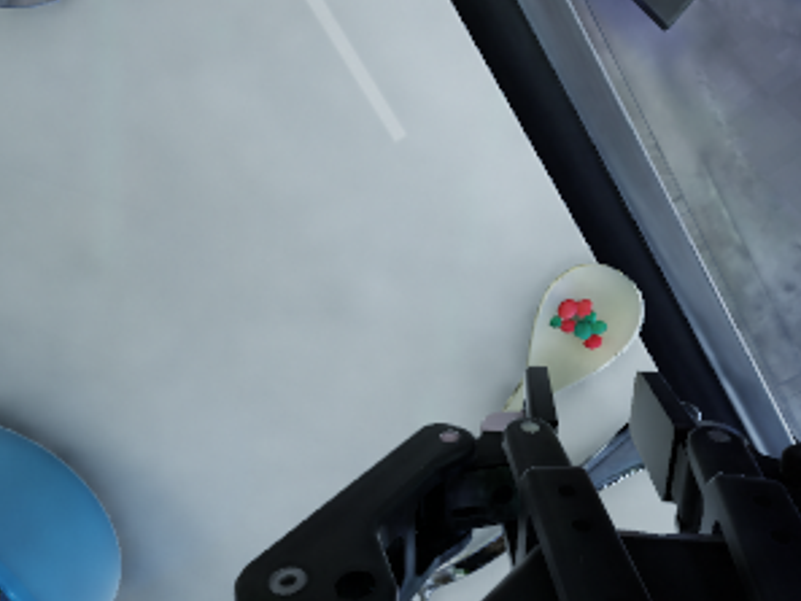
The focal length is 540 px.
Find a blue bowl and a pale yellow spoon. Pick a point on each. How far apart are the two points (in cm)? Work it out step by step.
Blue bowl: pixel (66, 526), depth: about 20.7 cm
Pale yellow spoon: pixel (562, 357), depth: about 19.9 cm
Offset across the image: about 20.1 cm
Depth offset = 20.7 - 19.9 = 0.8 cm
Total distance = sqrt(offset across the image^2 + depth offset^2) = sqrt(20.1^2 + 0.8^2) = 20.1 cm
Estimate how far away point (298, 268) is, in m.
0.199
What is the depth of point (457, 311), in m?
0.201
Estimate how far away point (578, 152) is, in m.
0.231
